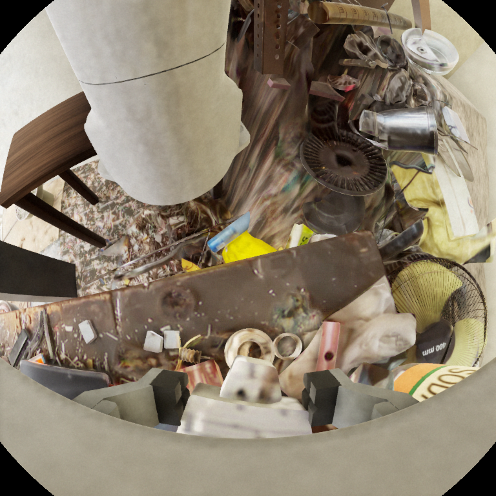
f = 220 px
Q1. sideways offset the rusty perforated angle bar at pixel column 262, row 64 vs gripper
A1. Right 1.0 in.

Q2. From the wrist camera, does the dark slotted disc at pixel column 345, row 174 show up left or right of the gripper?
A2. Right.

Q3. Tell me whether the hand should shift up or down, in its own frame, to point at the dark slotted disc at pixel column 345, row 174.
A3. Up.

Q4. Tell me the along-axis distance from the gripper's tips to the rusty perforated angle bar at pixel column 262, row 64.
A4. 6.0 in.

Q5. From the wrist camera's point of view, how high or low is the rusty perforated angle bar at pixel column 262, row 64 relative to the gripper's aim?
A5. Up 15.1 in.

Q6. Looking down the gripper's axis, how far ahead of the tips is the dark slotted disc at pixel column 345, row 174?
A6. 11.7 in.

